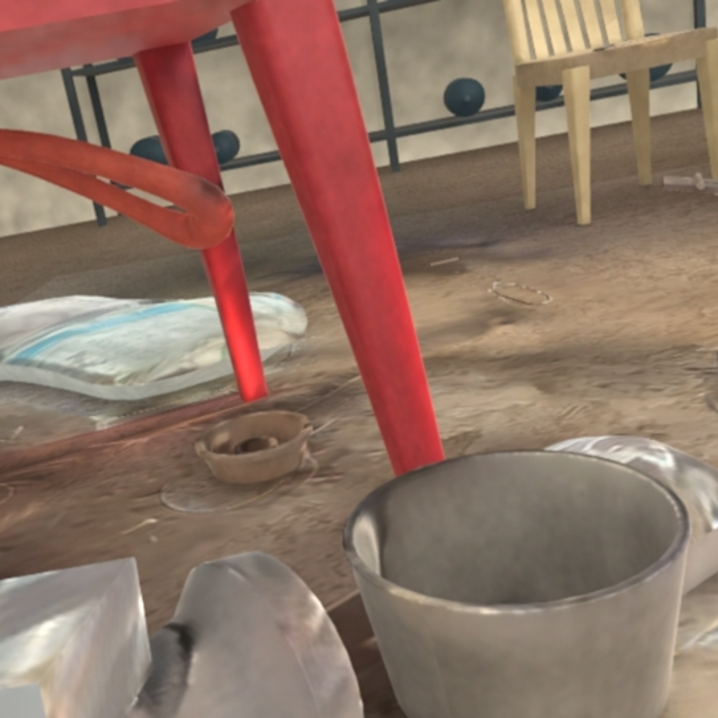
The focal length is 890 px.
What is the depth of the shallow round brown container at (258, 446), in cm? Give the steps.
Real span ≈ 13.5 cm
Edges: (205, 460), (311, 433)
Apparent span = √((311 - 205)² + (460 - 433)²) = 109 px
Distance from the camera = focal length · real span / apparent span = 890 · 13.5 / 109 = 110.2 cm
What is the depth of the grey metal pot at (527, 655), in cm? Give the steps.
Real span ≈ 20.0 cm
Edges: (364, 606), (679, 606)
Apparent span = 679 - 364 = 315 px
Distance from the camera = focal length · real span / apparent span = 890 · 20.0 / 315 = 56.5 cm
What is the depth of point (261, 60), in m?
0.817
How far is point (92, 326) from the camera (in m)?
1.767
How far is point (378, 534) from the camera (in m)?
0.711
